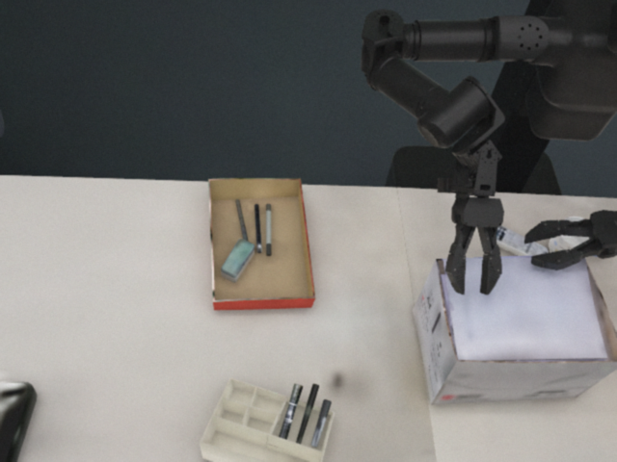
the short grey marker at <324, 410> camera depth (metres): 1.38
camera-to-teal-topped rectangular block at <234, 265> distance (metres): 1.59
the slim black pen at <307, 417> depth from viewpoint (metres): 1.38
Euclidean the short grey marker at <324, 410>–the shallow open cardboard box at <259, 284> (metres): 0.36
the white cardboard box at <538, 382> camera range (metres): 1.41
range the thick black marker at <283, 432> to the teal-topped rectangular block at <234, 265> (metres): 0.41
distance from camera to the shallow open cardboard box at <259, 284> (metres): 1.61
